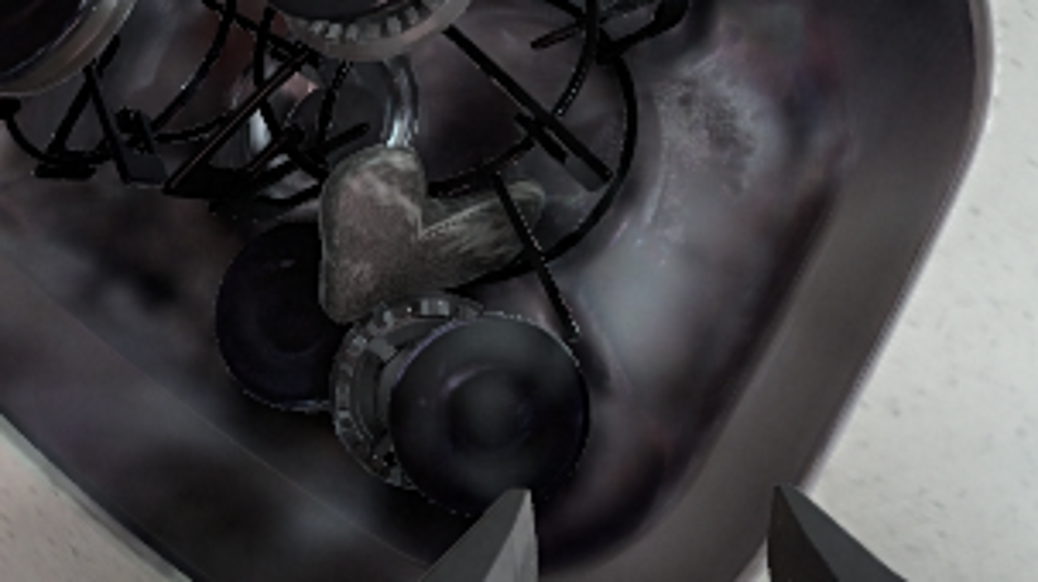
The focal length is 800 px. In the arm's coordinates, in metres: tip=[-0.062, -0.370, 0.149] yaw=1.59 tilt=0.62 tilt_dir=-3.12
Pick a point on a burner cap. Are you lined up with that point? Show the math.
Burner cap: pixel (525, 429)
Spot straight below the gripper: (644, 461)
Offset right in the image: about -0.044 m
Offset up in the image: about 0.013 m
Image right, in the arm's axes = (cos(yaw), sin(yaw)) = (cos(1.59), sin(1.59)) = (-0.019, 1.000)
Image up, in the arm's axes = (-sin(yaw), cos(yaw)) = (-1.000, -0.019)
Move = offset right * image right + offset up * image up = -0.044 * (-0.019, 1.000) + 0.013 * (-1.000, -0.019) = (-0.012, -0.044) m
Goal = tip + move = (-0.062, -0.370) + (-0.012, -0.044) = (-0.074, -0.414) m
Distance to move = sqrt((-0.012)^2 + (-0.044)^2) = 0.046 m
Lined up (within 0.02 m)? 0.046 >= 0.02, so no
